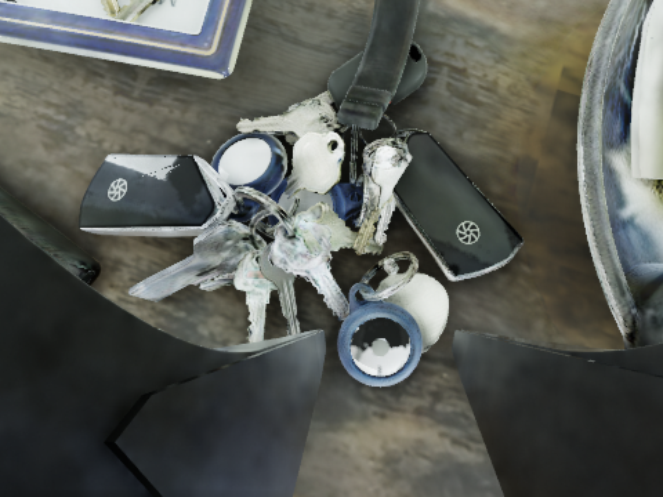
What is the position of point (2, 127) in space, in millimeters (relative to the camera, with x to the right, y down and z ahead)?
(-164, -62, 171)

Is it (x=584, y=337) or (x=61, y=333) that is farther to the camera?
(x=584, y=337)

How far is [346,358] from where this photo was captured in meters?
0.119

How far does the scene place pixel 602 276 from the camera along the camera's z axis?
0.082 metres

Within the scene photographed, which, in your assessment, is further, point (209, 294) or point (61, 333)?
point (209, 294)

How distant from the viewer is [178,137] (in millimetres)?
157

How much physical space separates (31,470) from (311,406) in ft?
0.274

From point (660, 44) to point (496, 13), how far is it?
0.257 ft

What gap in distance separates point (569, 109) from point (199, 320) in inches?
8.49

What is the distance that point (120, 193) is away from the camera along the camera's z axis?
13.6cm

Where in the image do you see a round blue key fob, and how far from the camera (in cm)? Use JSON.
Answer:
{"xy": [397, 330], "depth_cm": 11.6}

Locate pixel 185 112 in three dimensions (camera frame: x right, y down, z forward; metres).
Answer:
(-0.073, -0.071, 0.158)

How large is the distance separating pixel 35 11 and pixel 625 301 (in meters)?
0.266

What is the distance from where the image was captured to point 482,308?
0.408 ft

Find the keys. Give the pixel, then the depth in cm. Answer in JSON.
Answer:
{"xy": [477, 227], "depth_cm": 11.6}

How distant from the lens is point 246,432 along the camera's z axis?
0.052 m

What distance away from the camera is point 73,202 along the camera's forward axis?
160mm

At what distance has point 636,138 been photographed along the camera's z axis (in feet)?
0.350

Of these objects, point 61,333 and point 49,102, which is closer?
point 61,333

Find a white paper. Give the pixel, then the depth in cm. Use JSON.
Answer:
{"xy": [645, 144], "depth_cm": 10.5}
